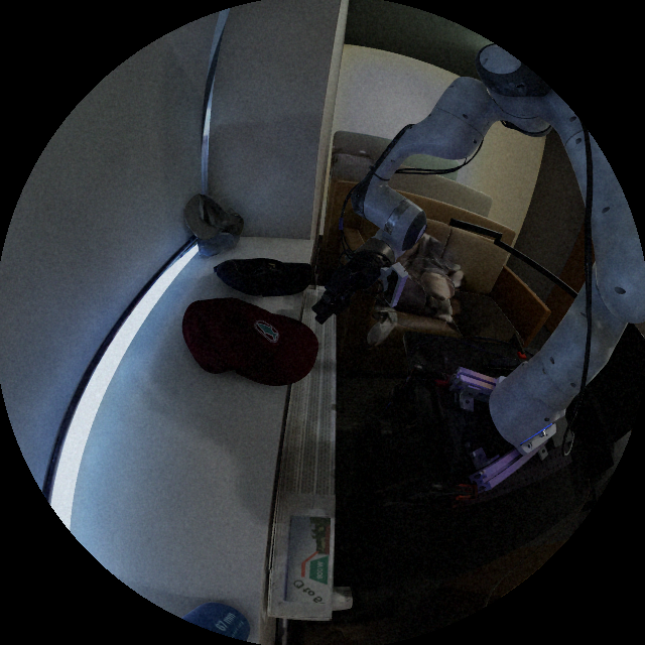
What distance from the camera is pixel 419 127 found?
27.9 centimetres

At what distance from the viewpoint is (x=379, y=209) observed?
16.84 inches

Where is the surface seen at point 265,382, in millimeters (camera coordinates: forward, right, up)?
(373, -98, -104)

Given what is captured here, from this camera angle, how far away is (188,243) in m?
0.684

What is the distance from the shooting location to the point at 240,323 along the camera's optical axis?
38.2 centimetres

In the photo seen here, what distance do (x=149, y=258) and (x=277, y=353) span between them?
45.3 centimetres

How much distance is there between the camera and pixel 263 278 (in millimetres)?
523

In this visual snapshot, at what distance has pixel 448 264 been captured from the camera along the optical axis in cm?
136.8

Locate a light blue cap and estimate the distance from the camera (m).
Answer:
(227, 238), 0.728 m

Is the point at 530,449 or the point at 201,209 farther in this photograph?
the point at 201,209

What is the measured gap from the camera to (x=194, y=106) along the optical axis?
1.399ft

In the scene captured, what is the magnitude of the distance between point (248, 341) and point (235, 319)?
0.170 ft

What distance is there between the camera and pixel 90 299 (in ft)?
0.872

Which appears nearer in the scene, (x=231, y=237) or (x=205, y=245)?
(x=205, y=245)

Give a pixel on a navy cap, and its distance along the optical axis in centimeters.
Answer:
(258, 280), 51.9 centimeters

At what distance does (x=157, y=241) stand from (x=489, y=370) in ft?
3.231

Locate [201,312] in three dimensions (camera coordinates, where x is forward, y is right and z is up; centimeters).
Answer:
(35.9, -21.4, 1.7)

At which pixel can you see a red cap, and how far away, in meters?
(235, 334), 0.355 meters

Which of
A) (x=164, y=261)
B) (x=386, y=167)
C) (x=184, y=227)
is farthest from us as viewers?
(x=184, y=227)

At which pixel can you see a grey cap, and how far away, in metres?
(198, 218), 0.676 metres

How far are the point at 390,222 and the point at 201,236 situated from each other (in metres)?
0.645
